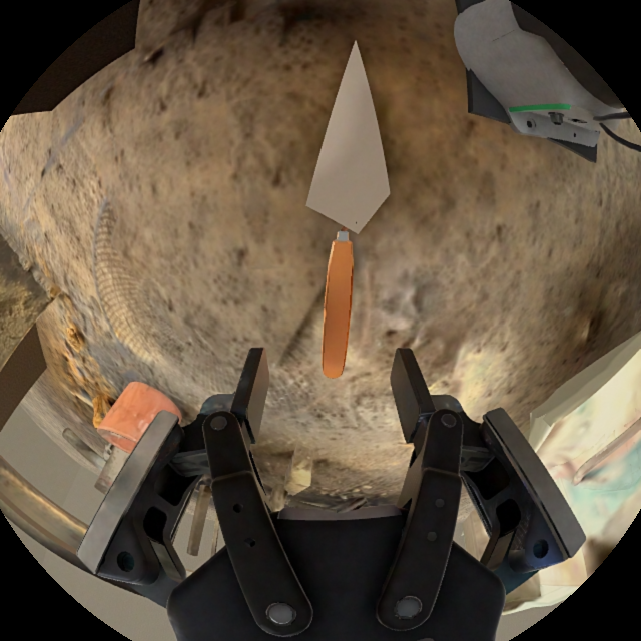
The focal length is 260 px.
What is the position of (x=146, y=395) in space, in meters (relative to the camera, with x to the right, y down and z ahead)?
(-0.332, 0.143, 0.397)

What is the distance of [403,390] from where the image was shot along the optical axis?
9.8 centimetres

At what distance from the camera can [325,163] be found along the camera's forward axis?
0.19m

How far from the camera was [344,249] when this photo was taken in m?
0.23

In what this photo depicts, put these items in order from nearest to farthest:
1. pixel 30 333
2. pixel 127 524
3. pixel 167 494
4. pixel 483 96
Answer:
1. pixel 127 524
2. pixel 167 494
3. pixel 483 96
4. pixel 30 333

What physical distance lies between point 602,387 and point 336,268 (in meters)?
0.24

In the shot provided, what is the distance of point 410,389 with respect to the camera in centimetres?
9.0

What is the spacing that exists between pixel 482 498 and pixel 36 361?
3.086ft

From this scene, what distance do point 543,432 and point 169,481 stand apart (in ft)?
0.73

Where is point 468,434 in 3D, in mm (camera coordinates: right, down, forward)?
(50, 38, 70)

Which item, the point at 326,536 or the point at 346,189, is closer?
the point at 326,536

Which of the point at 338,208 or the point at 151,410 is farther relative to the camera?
the point at 151,410

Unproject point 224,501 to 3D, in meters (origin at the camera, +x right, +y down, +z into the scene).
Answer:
(-0.022, 0.042, 0.047)

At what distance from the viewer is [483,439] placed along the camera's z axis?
66 millimetres

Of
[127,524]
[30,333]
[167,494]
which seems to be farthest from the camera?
[30,333]

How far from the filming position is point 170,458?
61mm

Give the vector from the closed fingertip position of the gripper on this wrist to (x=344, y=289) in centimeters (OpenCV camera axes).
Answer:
(1.9, -4.7, 13.3)

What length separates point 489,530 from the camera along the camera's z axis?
0.06 m

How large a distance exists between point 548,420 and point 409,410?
13.5 cm

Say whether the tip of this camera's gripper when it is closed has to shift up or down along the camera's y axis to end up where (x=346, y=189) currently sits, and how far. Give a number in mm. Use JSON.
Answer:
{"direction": "up", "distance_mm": 124}

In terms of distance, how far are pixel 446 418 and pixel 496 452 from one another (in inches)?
0.85

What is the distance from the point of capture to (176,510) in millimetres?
61

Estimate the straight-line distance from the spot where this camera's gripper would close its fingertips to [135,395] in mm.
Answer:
462

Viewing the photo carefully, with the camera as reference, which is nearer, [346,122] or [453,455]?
[453,455]

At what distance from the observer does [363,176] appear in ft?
0.60

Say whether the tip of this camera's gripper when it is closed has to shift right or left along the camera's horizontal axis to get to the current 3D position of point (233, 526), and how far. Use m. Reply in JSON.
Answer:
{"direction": "left", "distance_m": 0.024}

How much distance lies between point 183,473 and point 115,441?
52.7cm
